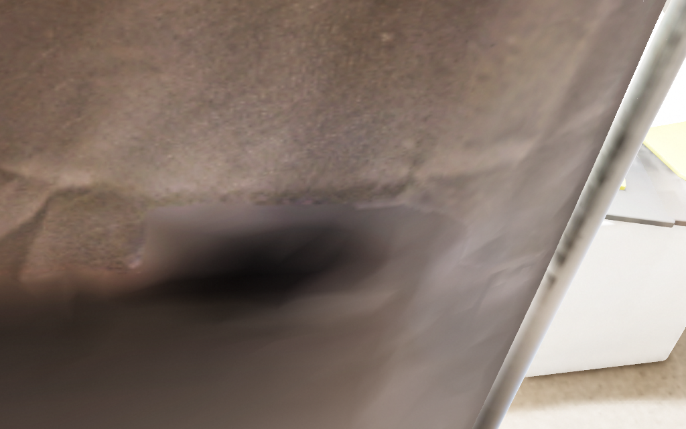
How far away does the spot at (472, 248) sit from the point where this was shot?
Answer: 869 millimeters
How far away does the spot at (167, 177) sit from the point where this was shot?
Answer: 741 millimeters
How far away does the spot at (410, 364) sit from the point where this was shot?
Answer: 961 millimeters
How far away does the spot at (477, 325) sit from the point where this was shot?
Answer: 965 millimeters
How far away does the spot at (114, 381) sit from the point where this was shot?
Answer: 875 millimeters
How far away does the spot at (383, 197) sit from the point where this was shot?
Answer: 781 millimeters
